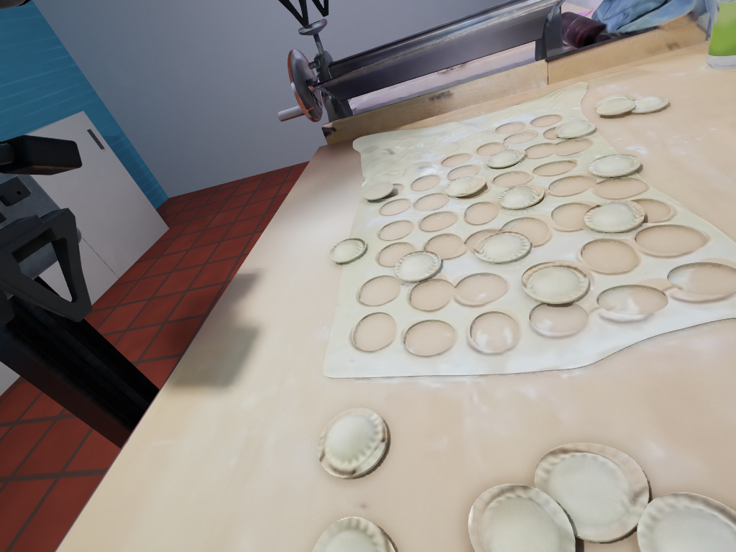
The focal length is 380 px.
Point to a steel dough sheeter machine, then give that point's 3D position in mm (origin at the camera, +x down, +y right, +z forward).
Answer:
[441,47], at (-442, 142, 731)

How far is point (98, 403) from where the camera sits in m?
0.720

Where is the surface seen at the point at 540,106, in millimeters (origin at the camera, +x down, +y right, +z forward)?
(-278, 282, 620)

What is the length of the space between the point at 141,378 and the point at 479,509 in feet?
2.643

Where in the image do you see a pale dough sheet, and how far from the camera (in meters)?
(430,146), 0.628 meters

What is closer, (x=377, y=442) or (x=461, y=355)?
(x=377, y=442)

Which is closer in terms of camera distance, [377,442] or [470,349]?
[377,442]

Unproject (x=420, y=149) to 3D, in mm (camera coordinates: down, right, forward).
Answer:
(-212, 88, 635)

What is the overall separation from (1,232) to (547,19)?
0.887 meters

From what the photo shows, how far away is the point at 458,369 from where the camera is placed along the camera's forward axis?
280 mm

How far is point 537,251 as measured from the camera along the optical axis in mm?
350

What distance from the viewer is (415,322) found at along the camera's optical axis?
1.079 ft

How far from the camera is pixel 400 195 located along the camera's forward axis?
52.7 cm

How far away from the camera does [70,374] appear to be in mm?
674

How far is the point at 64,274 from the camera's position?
0.278 metres

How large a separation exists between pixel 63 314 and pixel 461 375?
0.291 metres

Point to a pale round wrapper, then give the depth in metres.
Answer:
[572,287], 0.297 metres

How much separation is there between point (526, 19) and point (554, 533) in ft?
2.627

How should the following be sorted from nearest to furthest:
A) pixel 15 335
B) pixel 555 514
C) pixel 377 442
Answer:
1. pixel 555 514
2. pixel 377 442
3. pixel 15 335

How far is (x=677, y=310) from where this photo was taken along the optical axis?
0.261 m
